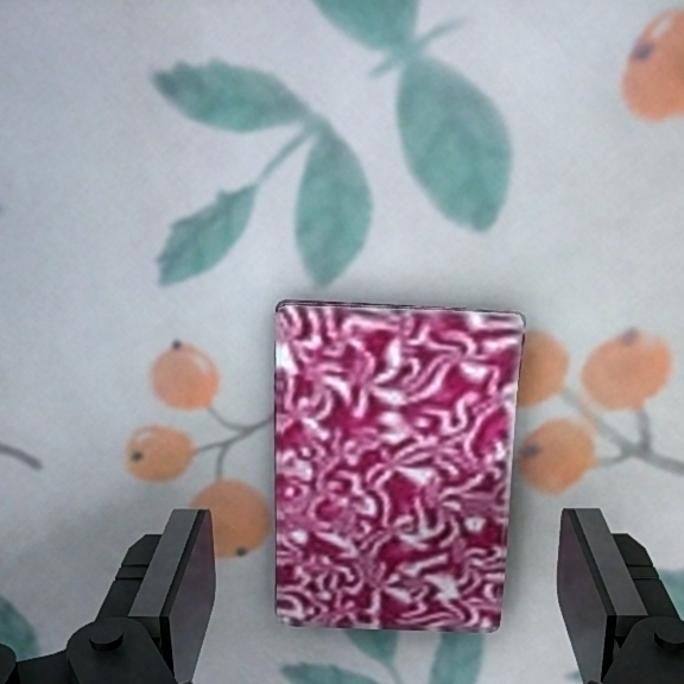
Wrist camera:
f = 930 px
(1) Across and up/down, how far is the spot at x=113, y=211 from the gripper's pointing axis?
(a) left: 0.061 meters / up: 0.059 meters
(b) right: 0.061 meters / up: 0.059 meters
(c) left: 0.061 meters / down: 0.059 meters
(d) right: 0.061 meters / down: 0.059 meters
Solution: a
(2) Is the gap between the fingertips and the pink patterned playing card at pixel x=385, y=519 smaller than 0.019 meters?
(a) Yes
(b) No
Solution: b
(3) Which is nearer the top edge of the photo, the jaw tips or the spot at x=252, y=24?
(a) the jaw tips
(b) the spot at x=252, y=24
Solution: b
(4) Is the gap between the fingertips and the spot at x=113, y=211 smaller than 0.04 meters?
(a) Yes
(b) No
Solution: b
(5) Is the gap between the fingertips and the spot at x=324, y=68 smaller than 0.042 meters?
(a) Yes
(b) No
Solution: b
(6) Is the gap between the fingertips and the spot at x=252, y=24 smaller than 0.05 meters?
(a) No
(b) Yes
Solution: a
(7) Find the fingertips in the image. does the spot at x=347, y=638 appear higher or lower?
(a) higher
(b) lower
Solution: b
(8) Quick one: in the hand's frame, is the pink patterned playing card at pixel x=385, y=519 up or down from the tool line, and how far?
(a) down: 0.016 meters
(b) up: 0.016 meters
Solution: a
